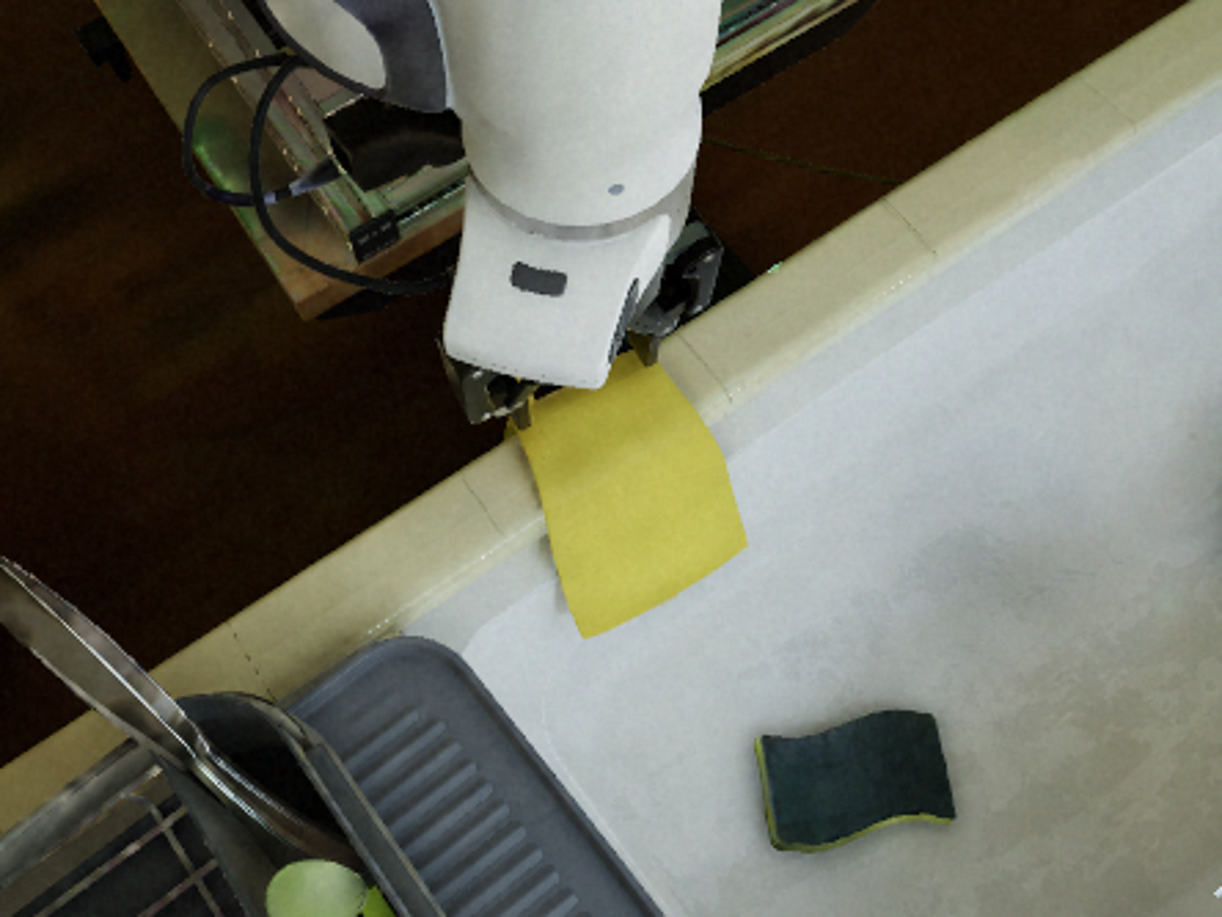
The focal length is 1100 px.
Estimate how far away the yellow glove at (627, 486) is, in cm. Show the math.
Actual size ≈ 11.2 cm
Edges: (547, 524), (718, 444)
Apparent size = sqrt((718 - 547)^2 + (524 - 444)^2) = 189 px
Depth = focal length * actual size / apparent size = 1100 * 11.2 / 189 = 65.2 cm
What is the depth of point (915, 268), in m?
0.655
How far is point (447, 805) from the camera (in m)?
0.543
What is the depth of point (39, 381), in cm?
176.3
